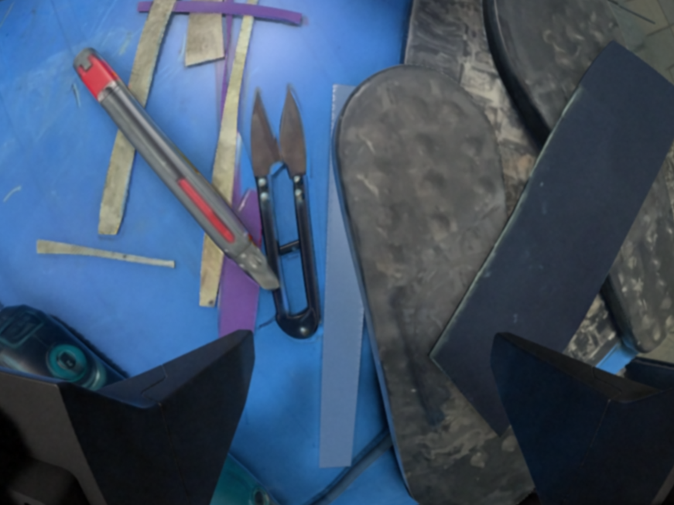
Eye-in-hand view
the point at (595, 162) camera distance: 16.5 centimetres.
the black thread snips @ (267, 162) z distance from camera: 17.4 centimetres.
viewer distance to the thin purple strip @ (258, 9): 16.0 centimetres.
the dark rectangular sheet @ (603, 165) camera depth: 16.5 centimetres.
